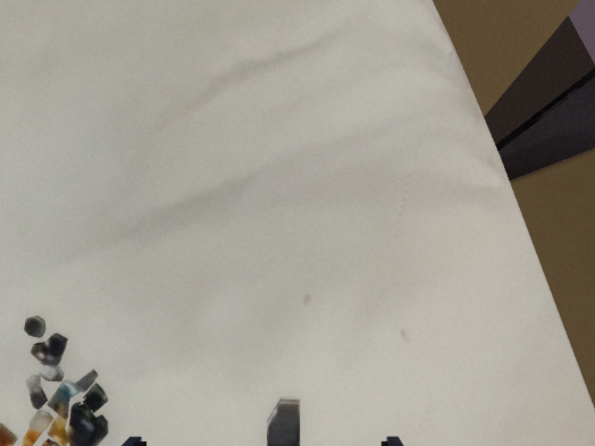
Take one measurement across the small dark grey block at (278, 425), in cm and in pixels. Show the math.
True size ≈ 1.6 cm
Edges: (266, 425), (299, 425)
Size in the image = 299 - 266 = 33 px
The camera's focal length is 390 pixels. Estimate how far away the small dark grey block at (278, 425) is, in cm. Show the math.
Distance from the camera = focal length · true size / size in the image = 390 · 1.6 / 33 = 18.9 cm
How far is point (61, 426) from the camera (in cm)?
19.3
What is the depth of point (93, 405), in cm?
19.0
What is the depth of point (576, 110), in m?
0.627
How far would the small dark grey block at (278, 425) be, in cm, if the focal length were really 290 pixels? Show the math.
Distance from the camera = focal length · true size / size in the image = 290 · 1.6 / 33 = 14.1 cm
